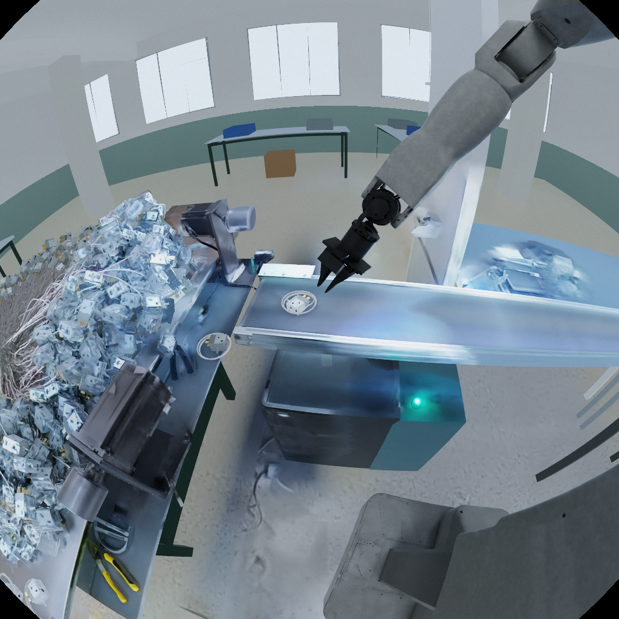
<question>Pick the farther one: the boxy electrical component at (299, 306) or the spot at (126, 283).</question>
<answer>the boxy electrical component at (299, 306)</answer>
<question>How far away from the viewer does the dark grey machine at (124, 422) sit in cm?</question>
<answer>32.1 cm</answer>
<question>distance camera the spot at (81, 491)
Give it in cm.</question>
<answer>23.7 cm</answer>
